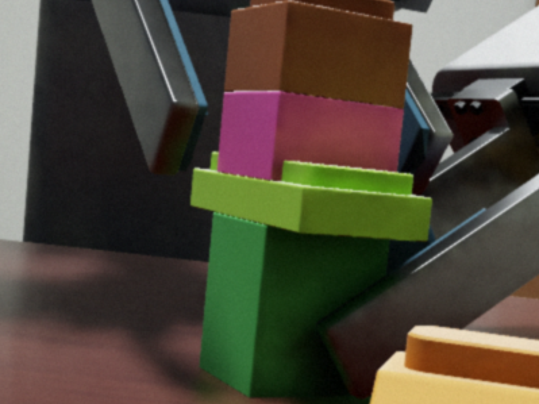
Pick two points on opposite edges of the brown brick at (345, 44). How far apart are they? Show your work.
Actual size ≈ 4.3 cm
Opposite edges: (229, 33), (410, 51)
Size in the image = √((410 − 229)² + (51 − 33)²) = 182 px
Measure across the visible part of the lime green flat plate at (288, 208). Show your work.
Actual size ≈ 1.5 cm
Opposite edges: (307, 233), (315, 163)
Size in the image = √((315 − 307)² + (233 − 163)²) = 70 px
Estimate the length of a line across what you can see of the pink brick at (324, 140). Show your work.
Actual size ≈ 4.3 cm
Opposite edges: (220, 131), (399, 147)
Size in the image = √((399 − 220)² + (147 − 131)²) = 180 px
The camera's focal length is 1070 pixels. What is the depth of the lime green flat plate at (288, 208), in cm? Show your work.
Distance = focal length × actual size / size in the image = 1070 × 1.5 / 70 = 22.9 cm
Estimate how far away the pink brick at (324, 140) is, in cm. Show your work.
Distance = focal length × actual size / size in the image = 1070 × 4.3 / 180 = 25.6 cm
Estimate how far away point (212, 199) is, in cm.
25.8
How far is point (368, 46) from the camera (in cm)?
23.8
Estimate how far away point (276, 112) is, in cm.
22.9
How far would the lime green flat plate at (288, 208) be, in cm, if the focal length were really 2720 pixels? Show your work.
Distance = focal length × actual size / size in the image = 2720 × 1.5 / 70 = 58.3 cm
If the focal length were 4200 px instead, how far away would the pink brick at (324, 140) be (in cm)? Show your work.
Distance = focal length × actual size / size in the image = 4200 × 4.3 / 180 = 100.3 cm
